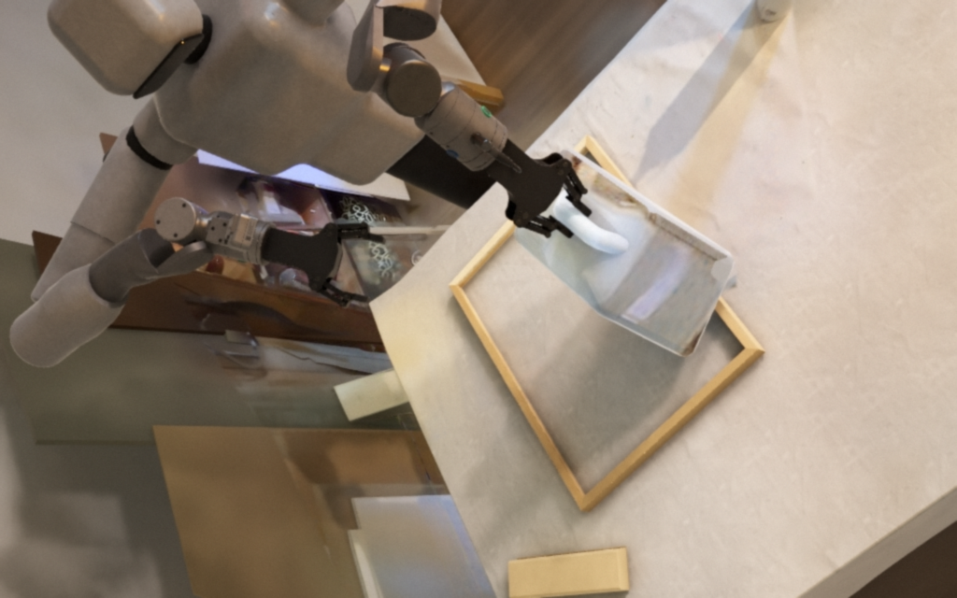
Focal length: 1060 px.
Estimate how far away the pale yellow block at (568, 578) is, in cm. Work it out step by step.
Real span ≈ 5.3 cm
Edges: (566, 552), (570, 595)
Apparent span = √((570 − 566)² + (595 − 552)²) = 43 px
Depth = focal length × real span ÷ apparent span = 1060 × 5.3 ÷ 43 = 130.7 cm
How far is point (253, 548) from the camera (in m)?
1.942
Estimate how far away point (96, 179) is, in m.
1.570
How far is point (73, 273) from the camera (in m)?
1.474
